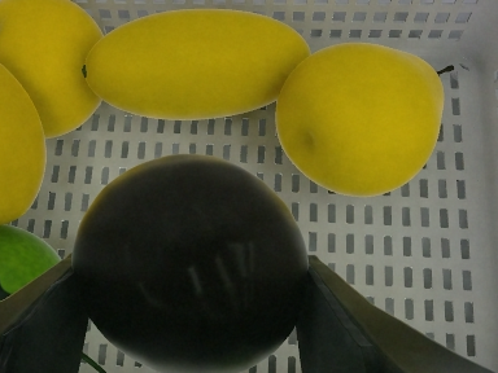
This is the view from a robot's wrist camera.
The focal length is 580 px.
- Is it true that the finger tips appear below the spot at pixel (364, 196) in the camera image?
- Yes.
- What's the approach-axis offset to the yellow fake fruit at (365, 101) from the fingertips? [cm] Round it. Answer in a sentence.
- Moving straight along its axis, the tool tip reaches the level of the yellow fake fruit at (365, 101) after 11 cm.
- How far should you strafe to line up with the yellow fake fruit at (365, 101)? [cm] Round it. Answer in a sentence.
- The left/right displacement of the yellow fake fruit at (365, 101) relative to the tool tip is 7 cm right.
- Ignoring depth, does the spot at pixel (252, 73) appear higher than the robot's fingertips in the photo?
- Yes.
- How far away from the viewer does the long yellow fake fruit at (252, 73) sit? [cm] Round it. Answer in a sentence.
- The distance between the camera and the long yellow fake fruit at (252, 73) comes out to 27 cm.
